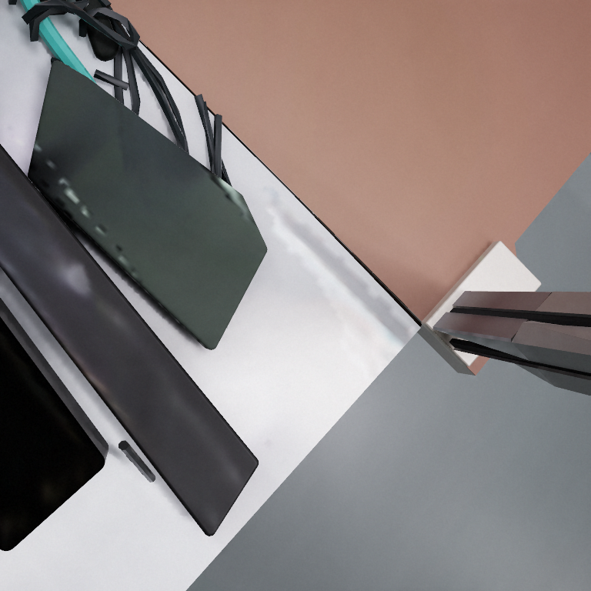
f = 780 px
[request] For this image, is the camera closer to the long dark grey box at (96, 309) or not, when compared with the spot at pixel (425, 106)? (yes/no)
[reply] Yes.
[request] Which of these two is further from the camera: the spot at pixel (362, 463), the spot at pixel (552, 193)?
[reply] spot at pixel (362, 463)
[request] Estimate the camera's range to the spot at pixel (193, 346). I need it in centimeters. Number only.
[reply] 55.8
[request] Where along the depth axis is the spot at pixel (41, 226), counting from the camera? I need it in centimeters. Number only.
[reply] 49.7
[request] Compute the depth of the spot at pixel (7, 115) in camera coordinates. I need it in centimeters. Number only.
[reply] 53.9
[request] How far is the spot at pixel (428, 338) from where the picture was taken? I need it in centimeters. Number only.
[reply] 61.7
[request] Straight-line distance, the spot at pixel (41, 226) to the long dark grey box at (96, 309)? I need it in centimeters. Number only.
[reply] 6.3
